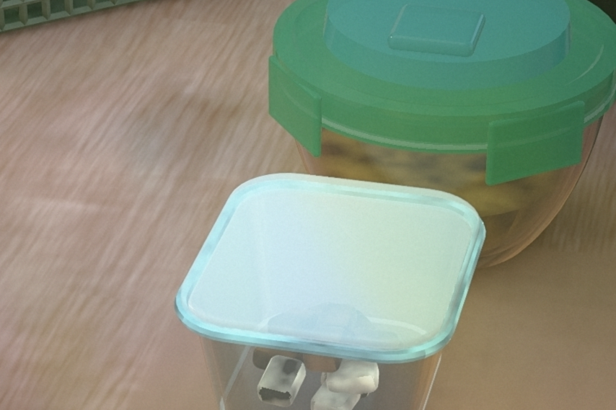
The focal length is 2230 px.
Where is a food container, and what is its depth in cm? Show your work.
Position in the image: (323, 263)
Edges: (178, 291), (467, 291)
Size in the image = 467 − 178 = 289 px
Real size ≈ 12.0 cm
Depth = focal length × real size ÷ size in the image = 2230 × 12.0 ÷ 289 = 92.6 cm
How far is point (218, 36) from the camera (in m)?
1.31
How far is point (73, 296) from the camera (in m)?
1.05
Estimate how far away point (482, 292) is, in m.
1.05
